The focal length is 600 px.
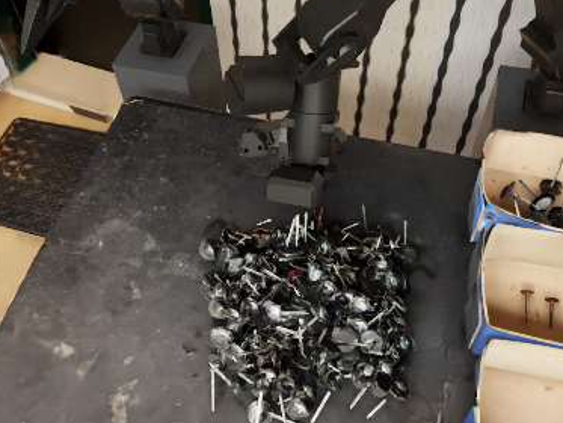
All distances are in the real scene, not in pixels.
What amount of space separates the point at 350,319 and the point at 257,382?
0.122m

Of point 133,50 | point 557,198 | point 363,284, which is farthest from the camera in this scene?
point 133,50

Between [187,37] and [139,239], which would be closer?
[139,239]

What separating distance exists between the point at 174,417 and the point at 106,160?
40.5 cm

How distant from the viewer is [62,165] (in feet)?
6.078

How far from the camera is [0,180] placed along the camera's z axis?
6.003 ft

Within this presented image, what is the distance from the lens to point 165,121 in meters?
0.925

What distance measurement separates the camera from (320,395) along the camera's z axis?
2.183ft

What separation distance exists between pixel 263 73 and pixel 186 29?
483 millimetres

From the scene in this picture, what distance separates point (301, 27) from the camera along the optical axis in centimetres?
64.6

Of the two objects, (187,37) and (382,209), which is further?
(187,37)

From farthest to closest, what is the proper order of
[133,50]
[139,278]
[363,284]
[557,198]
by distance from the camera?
1. [133,50]
2. [557,198]
3. [139,278]
4. [363,284]

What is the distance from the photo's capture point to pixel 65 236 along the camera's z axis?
80.1 centimetres

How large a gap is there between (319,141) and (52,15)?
0.323 m

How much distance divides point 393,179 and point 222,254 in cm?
26.2

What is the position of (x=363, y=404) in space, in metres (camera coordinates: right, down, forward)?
(0.087, 0.208, 0.659)

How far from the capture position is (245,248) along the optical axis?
0.746 m

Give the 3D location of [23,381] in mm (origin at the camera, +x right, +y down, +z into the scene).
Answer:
(-301, 198, 680)

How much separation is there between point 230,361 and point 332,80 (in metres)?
0.335

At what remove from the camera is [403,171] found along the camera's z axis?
2.788 ft

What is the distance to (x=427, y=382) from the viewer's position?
26.43 inches

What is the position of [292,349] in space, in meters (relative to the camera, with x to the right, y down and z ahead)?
(0.011, 0.154, 0.676)

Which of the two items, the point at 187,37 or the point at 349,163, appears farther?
the point at 187,37
